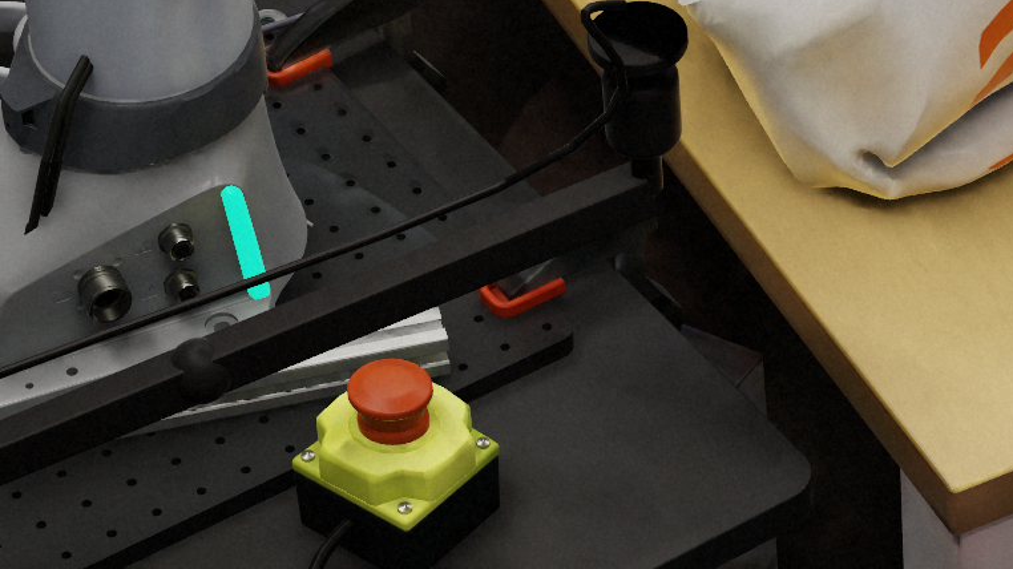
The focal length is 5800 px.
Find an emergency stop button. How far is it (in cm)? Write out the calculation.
Pixel: (414, 508)
Opposite edges: (321, 413), (471, 533)
Size in pixels = √((471 - 321)² + (533 - 413)²) = 192 px
True size ≈ 9.7 cm
Distance = focal length · true size / size in pixels = 5800 · 9.7 / 192 = 293.0 cm
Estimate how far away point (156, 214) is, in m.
2.845
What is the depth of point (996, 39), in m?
2.848
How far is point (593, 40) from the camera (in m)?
2.523
